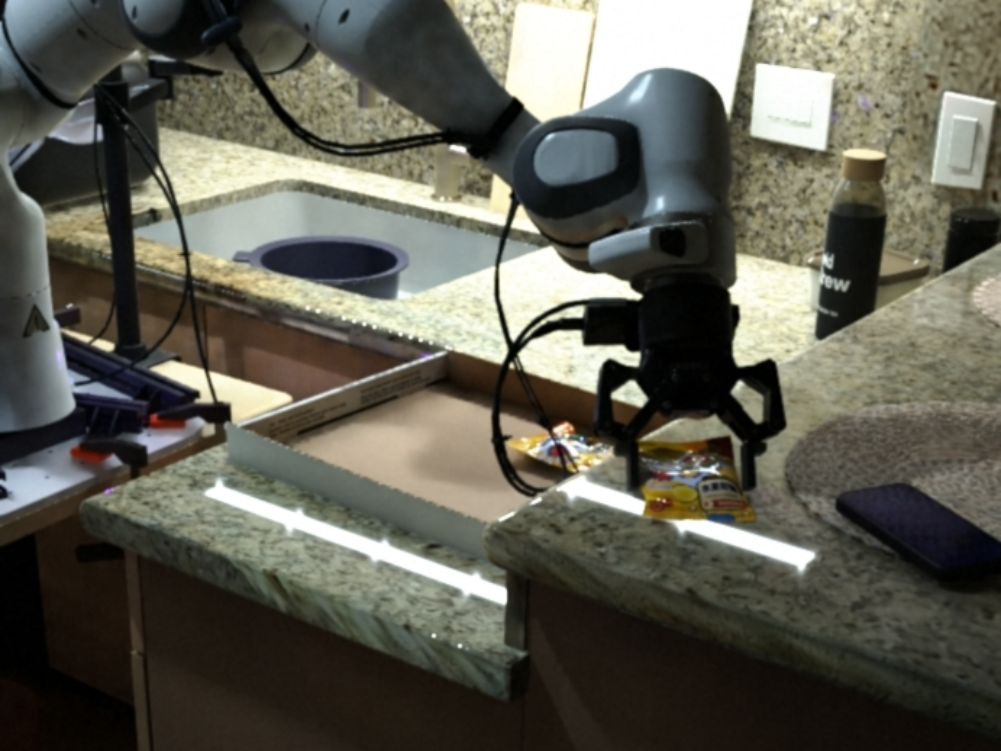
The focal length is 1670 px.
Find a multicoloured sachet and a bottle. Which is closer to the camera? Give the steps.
Multicoloured sachet: at (665, 467), depth ≈ 134.5 cm
Bottle: at (855, 250), depth ≈ 200.0 cm
Depths: 134.5 < 200.0
Answer: multicoloured sachet
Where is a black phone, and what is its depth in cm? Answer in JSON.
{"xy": [961, 542], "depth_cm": 124.3}
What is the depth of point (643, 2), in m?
2.34
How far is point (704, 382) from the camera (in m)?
1.33
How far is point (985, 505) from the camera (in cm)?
133.9
